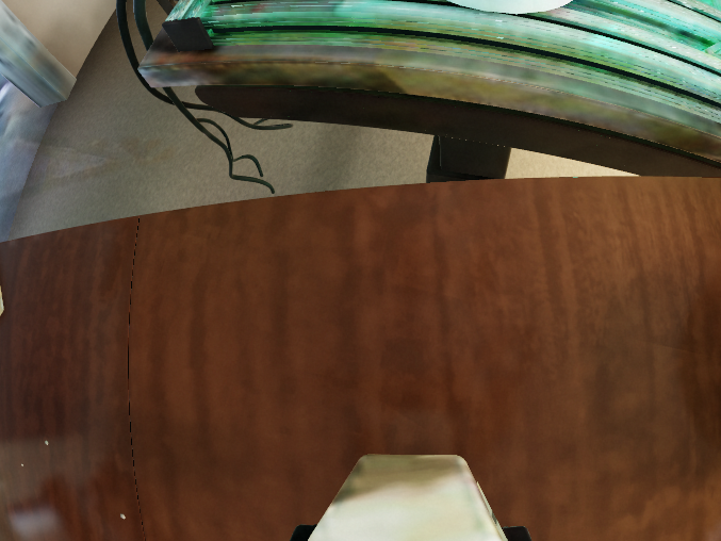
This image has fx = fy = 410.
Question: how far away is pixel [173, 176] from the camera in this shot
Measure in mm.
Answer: Pixel [173, 176] sits about 1192mm away.

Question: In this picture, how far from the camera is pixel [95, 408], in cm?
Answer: I'd estimate 23.0cm.

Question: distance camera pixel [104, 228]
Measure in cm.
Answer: About 26.1cm.

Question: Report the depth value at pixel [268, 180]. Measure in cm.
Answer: Looks like 112.8cm.

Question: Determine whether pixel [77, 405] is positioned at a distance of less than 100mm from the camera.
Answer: no

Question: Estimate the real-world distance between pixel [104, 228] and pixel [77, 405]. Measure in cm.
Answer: My estimate is 12.6cm.

